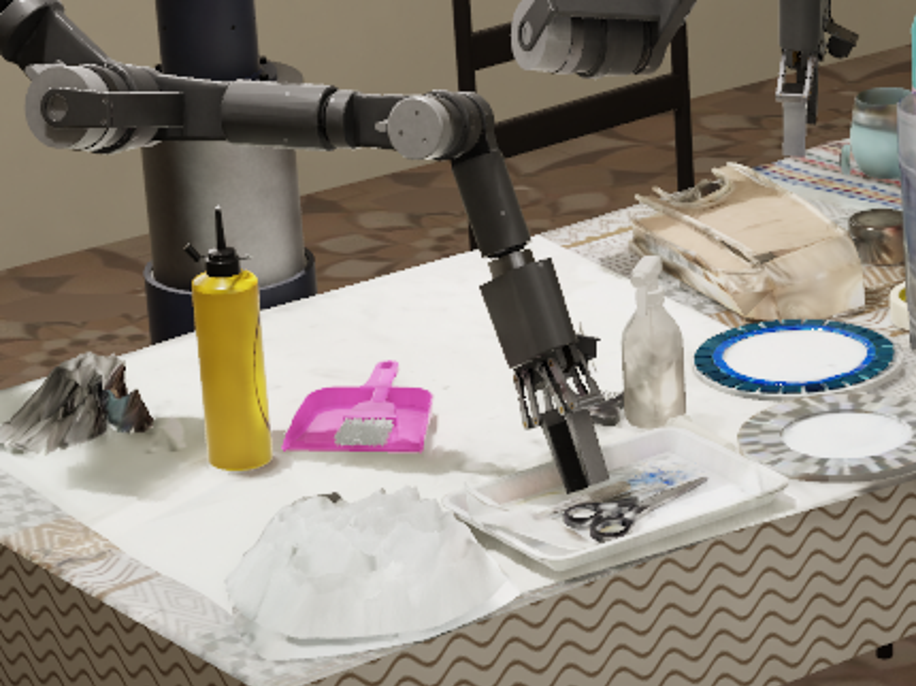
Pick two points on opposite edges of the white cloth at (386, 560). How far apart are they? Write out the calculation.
Real span ≈ 23.1 cm
Edge pixels: (226, 575), (487, 552)
Span in the image = √((487 − 226)² + (575 − 552)²) = 262 px
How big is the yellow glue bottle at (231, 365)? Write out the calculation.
Real span ≈ 18.7 cm
Edge pixels: (223, 277), (242, 470)
Span in the image = √((242 − 223)² + (470 − 277)²) = 194 px
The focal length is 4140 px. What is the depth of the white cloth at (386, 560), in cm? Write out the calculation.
Distance from the camera = focal length × real span / span in the image = 4140 × 23.1 / 262 = 365.0 cm
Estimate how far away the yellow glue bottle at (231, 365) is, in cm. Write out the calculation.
Distance from the camera = focal length × real span / span in the image = 4140 × 18.7 / 194 = 399.1 cm
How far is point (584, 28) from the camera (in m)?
4.153
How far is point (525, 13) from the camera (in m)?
4.170
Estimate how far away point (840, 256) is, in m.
4.166
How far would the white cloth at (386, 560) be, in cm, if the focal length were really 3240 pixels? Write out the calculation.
Distance from the camera = focal length × real span / span in the image = 3240 × 23.1 / 262 = 285.7 cm
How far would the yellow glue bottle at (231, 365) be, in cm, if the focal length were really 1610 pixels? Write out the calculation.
Distance from the camera = focal length × real span / span in the image = 1610 × 18.7 / 194 = 155.2 cm
